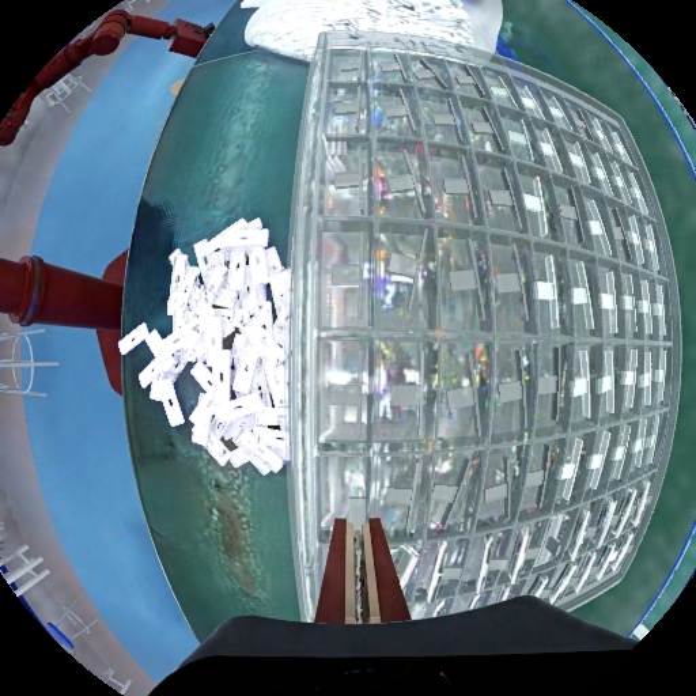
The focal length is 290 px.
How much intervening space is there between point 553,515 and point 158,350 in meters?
0.271

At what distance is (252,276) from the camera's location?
0.604 ft

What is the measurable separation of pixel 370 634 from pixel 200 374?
0.680ft

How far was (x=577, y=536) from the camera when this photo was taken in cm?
10.1

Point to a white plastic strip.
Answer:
(242, 384)

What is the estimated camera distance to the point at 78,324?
443 millimetres

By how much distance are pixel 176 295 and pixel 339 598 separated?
210mm

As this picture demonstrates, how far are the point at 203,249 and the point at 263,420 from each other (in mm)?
138

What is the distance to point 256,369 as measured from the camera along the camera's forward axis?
0.617ft

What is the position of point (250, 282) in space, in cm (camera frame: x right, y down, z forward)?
(-6.9, -4.7, 19.0)

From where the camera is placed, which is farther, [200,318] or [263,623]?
[200,318]

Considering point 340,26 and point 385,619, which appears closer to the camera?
point 385,619

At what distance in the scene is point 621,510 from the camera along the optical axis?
102mm

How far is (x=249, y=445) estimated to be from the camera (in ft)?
0.596

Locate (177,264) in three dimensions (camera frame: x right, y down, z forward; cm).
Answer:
(-13.4, -6.6, 19.0)

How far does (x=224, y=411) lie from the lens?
0.176m

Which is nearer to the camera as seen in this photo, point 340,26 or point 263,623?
point 263,623

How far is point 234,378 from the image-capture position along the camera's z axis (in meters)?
0.190
